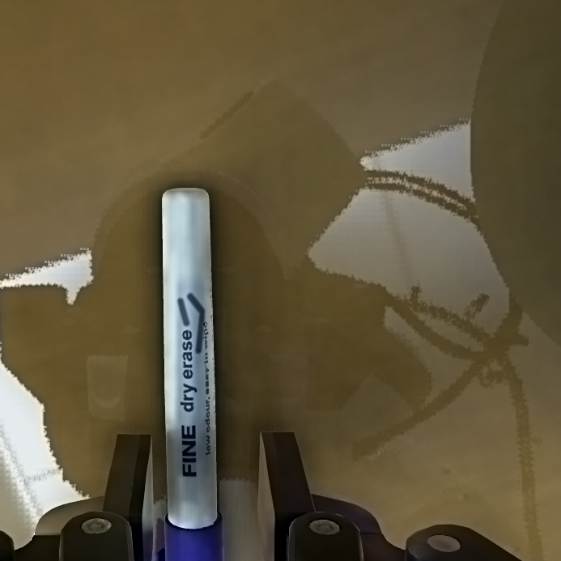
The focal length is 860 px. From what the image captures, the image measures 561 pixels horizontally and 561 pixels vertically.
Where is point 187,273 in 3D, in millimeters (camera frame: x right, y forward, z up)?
(-19, 173, 1)

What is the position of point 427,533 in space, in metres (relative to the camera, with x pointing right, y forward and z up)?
(0.024, 0.141, -0.042)

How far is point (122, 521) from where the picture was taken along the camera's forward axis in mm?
141

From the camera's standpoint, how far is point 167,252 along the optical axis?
0.571ft

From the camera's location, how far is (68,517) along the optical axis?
5.97 inches

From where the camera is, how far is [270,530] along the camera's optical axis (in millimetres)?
158

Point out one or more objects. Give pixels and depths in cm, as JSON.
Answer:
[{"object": "white marker", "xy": [182, 313], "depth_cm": 17.5}]

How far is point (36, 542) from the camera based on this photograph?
14.3 cm

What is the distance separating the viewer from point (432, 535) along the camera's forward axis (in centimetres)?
14.1

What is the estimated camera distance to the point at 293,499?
0.156 metres

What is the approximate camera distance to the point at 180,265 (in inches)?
6.81
